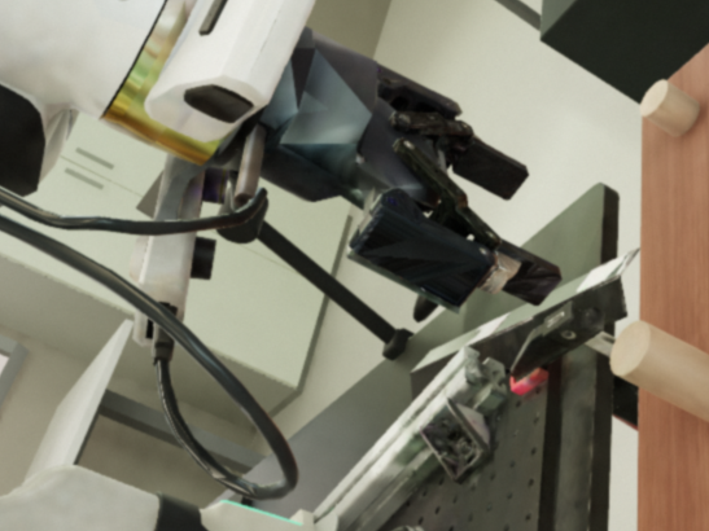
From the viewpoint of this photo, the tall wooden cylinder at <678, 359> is 51.2 cm away.
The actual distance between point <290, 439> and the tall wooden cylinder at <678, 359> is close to 82.3 cm.
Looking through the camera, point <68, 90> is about 43.2 cm away.
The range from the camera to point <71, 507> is 79.6 cm.
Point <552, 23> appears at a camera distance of 199.9 cm.
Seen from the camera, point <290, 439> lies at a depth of 128.3 cm.
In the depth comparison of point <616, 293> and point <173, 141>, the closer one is point <173, 141>.
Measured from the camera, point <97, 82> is 42.0 cm away.
